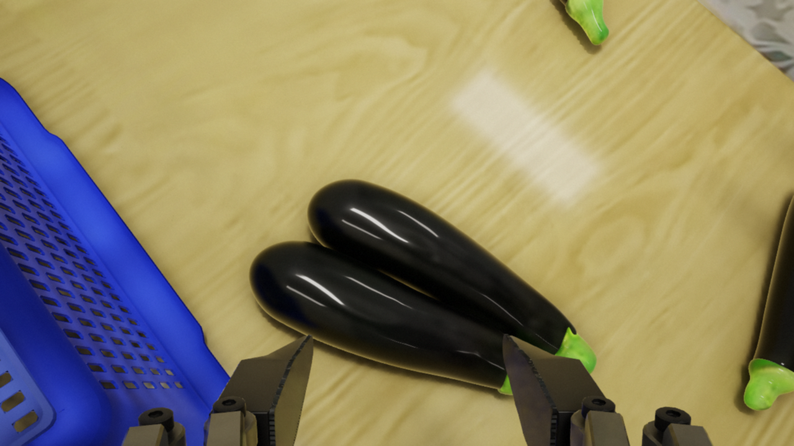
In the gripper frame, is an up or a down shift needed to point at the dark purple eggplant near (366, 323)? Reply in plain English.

The gripper should go down.

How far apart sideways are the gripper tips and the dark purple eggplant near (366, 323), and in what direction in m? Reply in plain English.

Estimate: 0.017 m left.

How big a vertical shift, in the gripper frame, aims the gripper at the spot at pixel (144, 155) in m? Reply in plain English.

That's 0.042 m up, gripper frame.

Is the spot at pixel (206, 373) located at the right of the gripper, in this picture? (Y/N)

N.

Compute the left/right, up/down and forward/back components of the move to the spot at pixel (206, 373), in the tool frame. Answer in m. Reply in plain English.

The gripper should go 0.092 m left, 0.054 m down and 0.095 m forward.

